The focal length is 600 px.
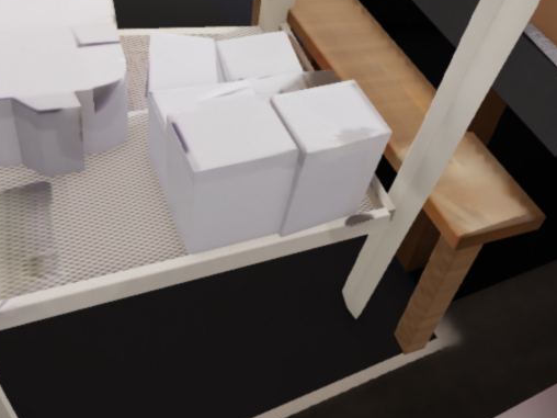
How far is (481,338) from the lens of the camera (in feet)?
2.375

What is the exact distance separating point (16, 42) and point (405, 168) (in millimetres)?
352

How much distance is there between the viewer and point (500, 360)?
70.5 cm

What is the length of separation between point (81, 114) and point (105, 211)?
80mm

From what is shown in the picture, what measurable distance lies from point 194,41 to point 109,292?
9.54 inches

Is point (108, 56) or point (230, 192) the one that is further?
point (108, 56)

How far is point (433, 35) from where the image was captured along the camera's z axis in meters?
1.190

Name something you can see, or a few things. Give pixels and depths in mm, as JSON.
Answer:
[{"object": "white rack", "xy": [74, 263], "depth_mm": 483}]

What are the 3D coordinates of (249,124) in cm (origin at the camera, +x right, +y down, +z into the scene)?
(-1.9, -6.2, 44.5)

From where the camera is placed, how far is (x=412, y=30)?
1.194 metres

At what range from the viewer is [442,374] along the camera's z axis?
0.686 m

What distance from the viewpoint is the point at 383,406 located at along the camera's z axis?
65.5 cm

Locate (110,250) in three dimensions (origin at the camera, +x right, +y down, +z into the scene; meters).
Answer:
(-0.129, 0.033, 0.495)

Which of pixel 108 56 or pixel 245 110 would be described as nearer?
pixel 245 110

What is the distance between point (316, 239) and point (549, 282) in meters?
0.455

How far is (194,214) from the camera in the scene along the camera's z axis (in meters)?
0.441

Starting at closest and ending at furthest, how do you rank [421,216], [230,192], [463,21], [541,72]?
[230,192] → [541,72] → [463,21] → [421,216]

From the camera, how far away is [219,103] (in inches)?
20.05
